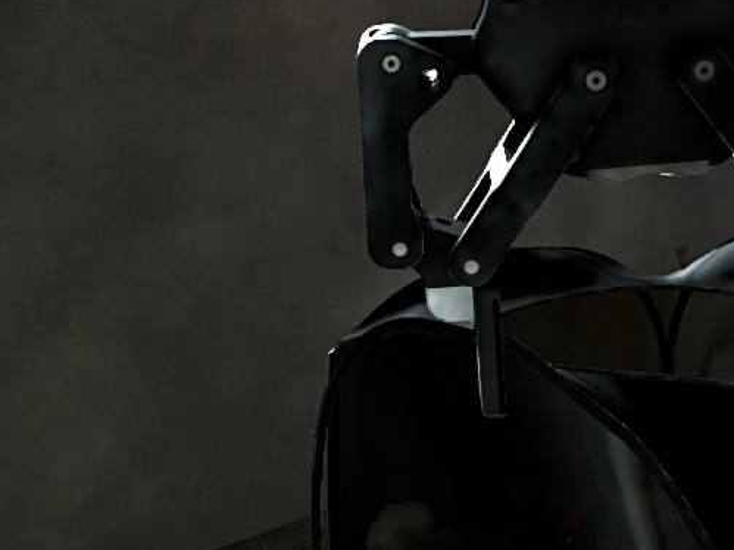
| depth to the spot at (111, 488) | 4.3 ft |
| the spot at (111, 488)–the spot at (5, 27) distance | 1.6 ft |
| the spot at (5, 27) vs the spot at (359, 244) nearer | the spot at (5, 27) |
